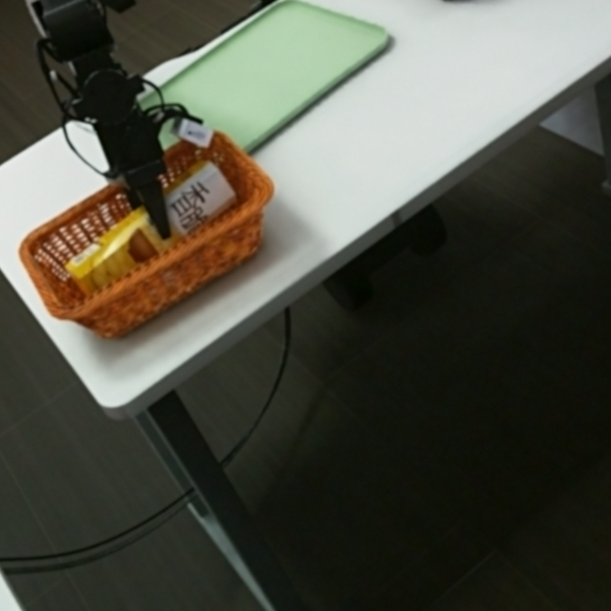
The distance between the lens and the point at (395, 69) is 143 cm.
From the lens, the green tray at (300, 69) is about 149 cm away.
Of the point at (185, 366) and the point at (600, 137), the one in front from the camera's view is the point at (185, 366).
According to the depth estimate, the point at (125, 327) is 121 cm from the camera.
